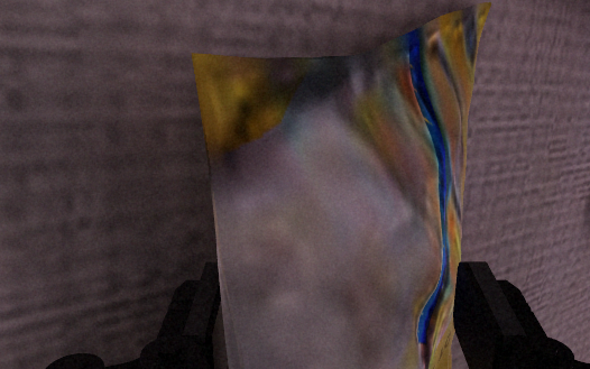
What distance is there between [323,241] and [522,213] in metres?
0.207

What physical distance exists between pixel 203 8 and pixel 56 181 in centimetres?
5.6

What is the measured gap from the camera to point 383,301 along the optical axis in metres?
0.162

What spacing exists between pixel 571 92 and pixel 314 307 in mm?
231

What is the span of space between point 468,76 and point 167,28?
109 mm

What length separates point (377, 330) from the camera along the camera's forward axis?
0.163m

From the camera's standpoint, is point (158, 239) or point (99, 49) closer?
point (99, 49)

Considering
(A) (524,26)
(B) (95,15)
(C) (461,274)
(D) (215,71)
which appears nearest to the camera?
(D) (215,71)

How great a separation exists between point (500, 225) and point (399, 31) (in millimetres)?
128

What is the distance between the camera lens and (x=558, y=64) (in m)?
0.302

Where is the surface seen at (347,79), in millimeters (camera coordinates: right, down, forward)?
(12, -25, 154)

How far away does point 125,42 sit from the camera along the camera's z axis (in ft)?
0.509

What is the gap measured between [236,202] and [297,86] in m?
0.029

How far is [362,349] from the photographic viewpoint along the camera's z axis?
0.530 ft

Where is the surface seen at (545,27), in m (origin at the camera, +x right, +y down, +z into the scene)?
(0.110, -0.069, 0.285)

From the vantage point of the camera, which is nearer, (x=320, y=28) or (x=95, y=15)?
(x=95, y=15)

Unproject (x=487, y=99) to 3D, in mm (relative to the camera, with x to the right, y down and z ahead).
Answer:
(80, -35, 269)

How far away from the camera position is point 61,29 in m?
0.144

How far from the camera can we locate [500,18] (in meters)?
0.260

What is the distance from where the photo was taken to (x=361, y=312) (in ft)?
0.516

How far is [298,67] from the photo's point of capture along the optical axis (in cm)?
13.6

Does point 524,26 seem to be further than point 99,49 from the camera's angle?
Yes

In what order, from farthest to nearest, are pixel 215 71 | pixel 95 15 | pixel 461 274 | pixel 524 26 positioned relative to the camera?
1. pixel 524 26
2. pixel 461 274
3. pixel 95 15
4. pixel 215 71
